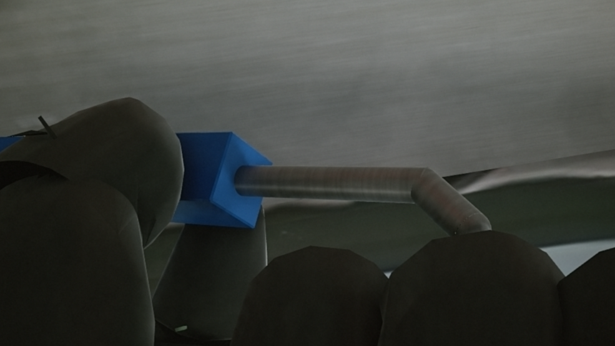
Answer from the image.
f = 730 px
Can you tell if the spot at 64,81 is closer to the camera than the spot at 262,340?

no

Can you tell if the spot at 456,208 is closer to the camera than the spot at 42,269?

no

Can you tell if the spot at 143,313 is closer to the camera than the spot at 489,138?

yes

What's the distance between the spot at 456,208 and the spot at 42,269?

around 51 mm

Camera-to-spot at 217,98 range?

around 379 mm

